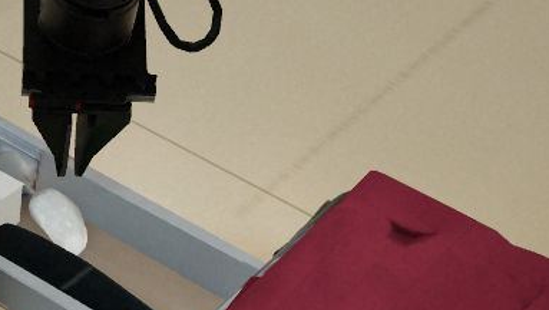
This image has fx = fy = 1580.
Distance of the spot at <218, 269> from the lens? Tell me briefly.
Roughly 1.067 m.

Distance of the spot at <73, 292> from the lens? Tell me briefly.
Roughly 1.030 m.

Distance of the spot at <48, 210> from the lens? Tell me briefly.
Roughly 1.108 m.

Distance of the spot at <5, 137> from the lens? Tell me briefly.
Roughly 1.129 m.

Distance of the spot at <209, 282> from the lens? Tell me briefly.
Roughly 1.078 m.

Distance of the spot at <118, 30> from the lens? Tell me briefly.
Roughly 0.921 m.

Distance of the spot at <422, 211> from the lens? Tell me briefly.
1.012 m.

